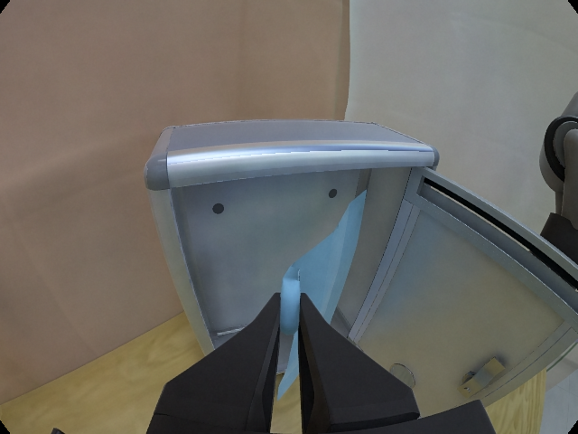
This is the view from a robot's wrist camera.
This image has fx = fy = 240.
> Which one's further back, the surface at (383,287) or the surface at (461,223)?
The surface at (383,287)
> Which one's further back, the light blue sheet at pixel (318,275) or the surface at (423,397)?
The surface at (423,397)
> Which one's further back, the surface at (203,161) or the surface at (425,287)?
The surface at (425,287)
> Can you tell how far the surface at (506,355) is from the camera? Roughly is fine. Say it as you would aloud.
Ten centimetres
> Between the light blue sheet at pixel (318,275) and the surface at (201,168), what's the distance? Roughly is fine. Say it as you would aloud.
Eight centimetres
